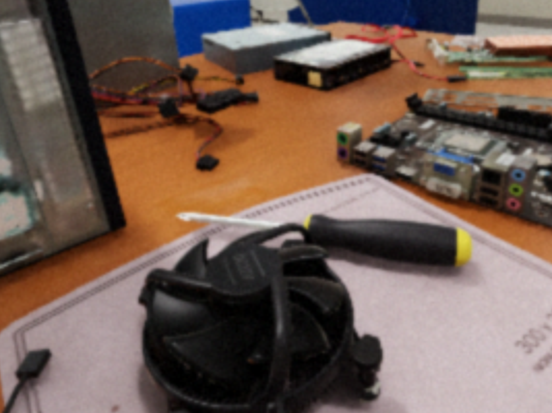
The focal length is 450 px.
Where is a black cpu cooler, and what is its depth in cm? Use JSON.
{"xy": [199, 347], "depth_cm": 16.5}
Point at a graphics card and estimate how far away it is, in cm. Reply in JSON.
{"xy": [524, 46], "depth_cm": 63.7}
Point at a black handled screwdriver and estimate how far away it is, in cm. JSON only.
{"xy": [445, 252], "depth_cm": 24.9}
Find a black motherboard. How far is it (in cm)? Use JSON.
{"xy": [491, 147], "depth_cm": 38.7}
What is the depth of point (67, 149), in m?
0.273
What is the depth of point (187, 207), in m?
0.343
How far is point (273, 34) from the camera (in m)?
0.741
